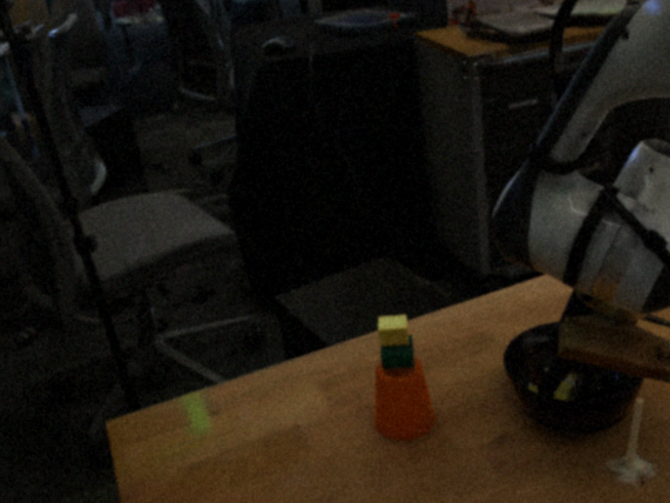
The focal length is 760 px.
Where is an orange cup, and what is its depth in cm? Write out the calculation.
Position in the image: (412, 418)
Opposite edges: (398, 369), (407, 440)
Span in pixels = sqrt((407 - 398)**2 + (440 - 369)**2) = 72 px
Actual span ~ 9.0 cm
Distance = focal length * actual span / span in pixels = 760 * 9.0 / 72 = 95.0 cm
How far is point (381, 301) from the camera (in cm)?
173.7
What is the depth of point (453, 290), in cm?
276.3
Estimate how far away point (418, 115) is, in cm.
259.9
